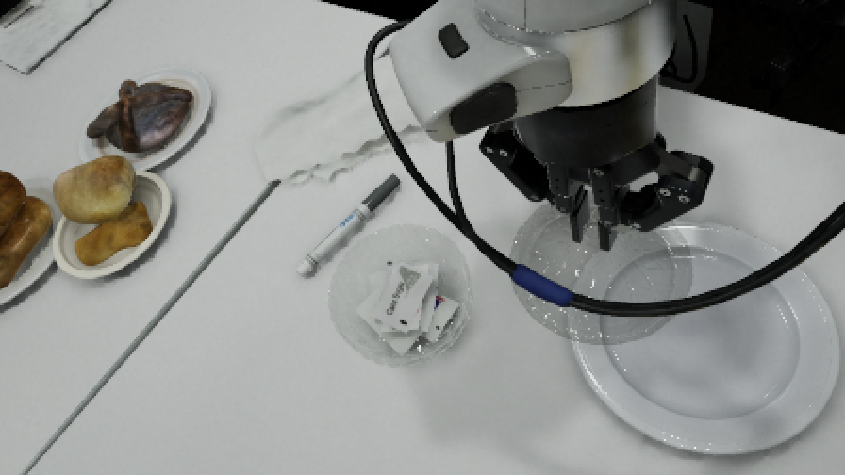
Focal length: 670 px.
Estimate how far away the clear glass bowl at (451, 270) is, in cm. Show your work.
Real size ~ 12.6 cm
Edge pixels: (330, 295), (472, 295)
Apparent size = 472 - 330 = 142 px
Depth = focal length * real size / apparent size = 670 * 12.6 / 142 = 59.5 cm
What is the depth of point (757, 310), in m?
0.520
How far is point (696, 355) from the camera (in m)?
0.512
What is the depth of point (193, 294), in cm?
68.7
